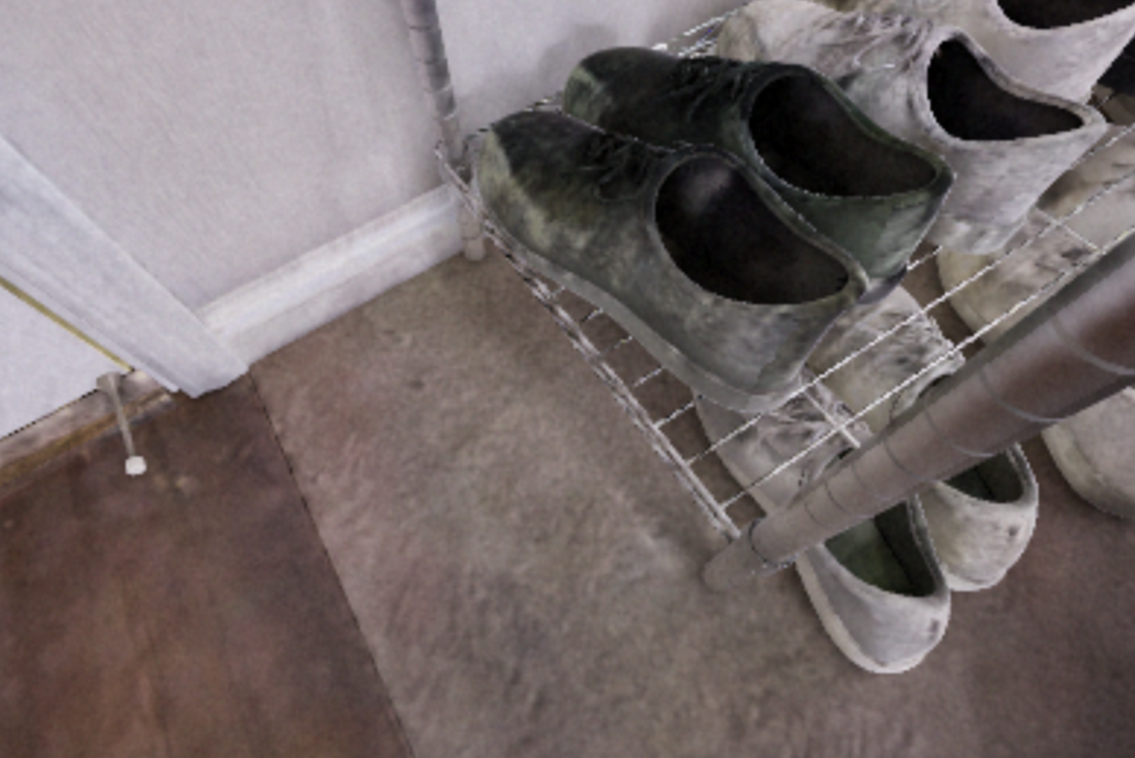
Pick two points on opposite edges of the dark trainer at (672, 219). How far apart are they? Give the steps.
Real size ~ 12.3 cm
Endpoints: (604, 309), (725, 151)
Apparent size = sqrt((725 - 604)**2 + (309 - 151)**2) = 199 px
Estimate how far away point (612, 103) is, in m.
0.44
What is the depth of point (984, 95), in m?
0.40
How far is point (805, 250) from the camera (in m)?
0.33
